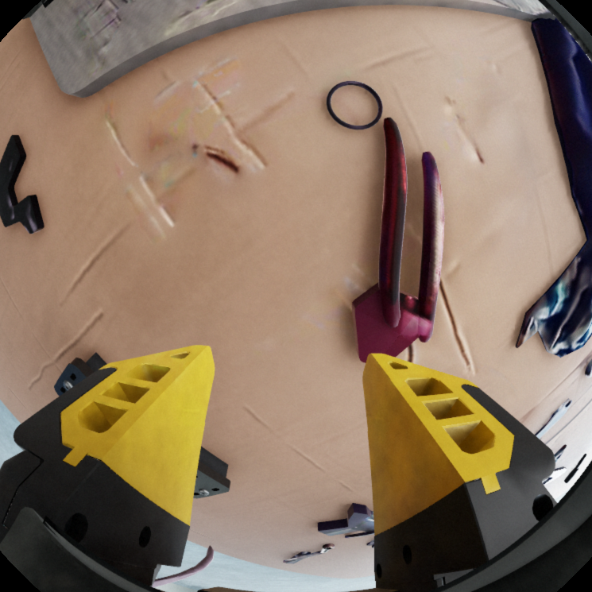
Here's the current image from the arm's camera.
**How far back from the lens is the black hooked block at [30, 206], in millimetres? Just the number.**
135

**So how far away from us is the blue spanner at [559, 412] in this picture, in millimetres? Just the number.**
244

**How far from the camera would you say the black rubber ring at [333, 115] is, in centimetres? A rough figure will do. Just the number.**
13

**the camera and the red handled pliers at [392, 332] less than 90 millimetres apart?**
Nope.

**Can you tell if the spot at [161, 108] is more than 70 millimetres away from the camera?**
Yep.

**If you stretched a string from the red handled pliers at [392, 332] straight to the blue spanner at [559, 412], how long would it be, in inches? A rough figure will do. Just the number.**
15

